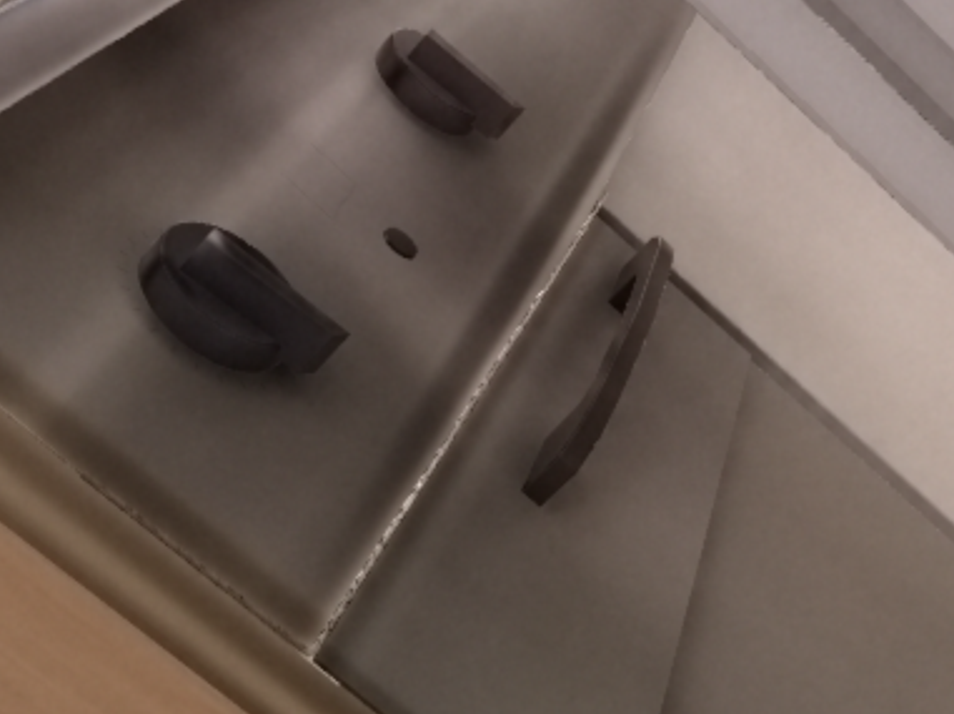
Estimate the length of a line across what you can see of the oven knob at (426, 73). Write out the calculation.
Actual size ≈ 5.0 cm
Endpoints: (386, 39), (500, 137)
Size in pixels = sqrt((500 - 386)^2 + (137 - 39)^2) = 150 px
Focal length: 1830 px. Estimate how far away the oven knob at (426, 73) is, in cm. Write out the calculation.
Depth = focal length * actual size / size in pixels = 1830 * 5.0 / 150 = 61.0 cm
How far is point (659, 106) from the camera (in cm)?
79.0
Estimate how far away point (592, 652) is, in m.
0.470
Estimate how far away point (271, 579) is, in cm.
40.2
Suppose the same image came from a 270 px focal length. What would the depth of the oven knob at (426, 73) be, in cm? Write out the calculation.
Depth = focal length * actual size / size in pixels = 270 * 5.0 / 150 = 9.0 cm
